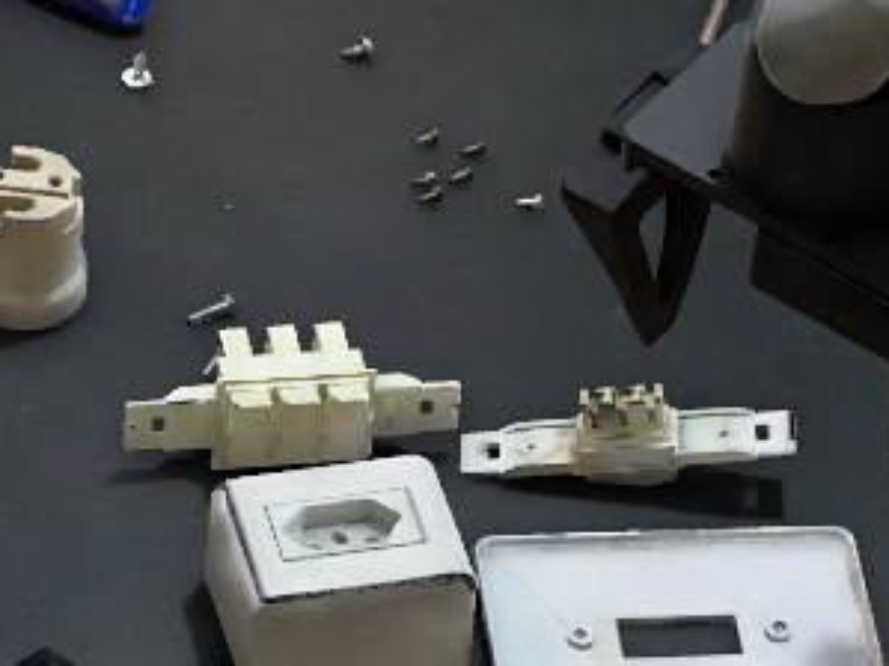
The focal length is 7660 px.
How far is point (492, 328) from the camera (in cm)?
243.3
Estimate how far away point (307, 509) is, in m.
2.30
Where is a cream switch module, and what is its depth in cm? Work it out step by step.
Position in the image: (313, 393)
Endpoints: (125, 405), (458, 383)
Size in the image = √((458 − 125)² + (405 − 383)²) = 334 px
True size ≈ 10.4 cm
Depth = focal length × true size ÷ size in the image = 7660 × 10.4 ÷ 334 = 238.5 cm
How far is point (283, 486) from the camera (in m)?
2.31
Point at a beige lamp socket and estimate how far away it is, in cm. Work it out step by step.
Position in the image: (7, 239)
Endpoints: (20, 146), (20, 330)
Size in the image = 330 − 146 = 184 px
True size ≈ 5.8 cm
Depth = focal length × true size ÷ size in the image = 7660 × 5.8 ÷ 184 = 241.5 cm
